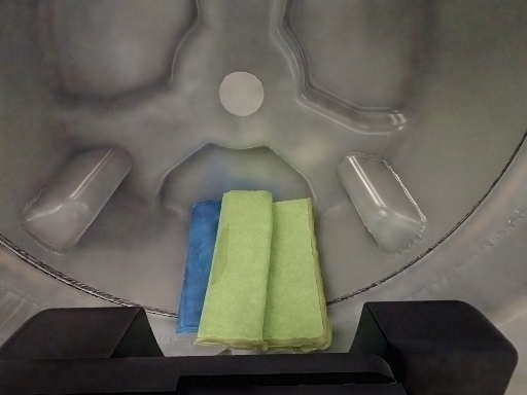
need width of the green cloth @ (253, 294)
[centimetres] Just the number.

6.3

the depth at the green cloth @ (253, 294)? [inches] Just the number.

6.1

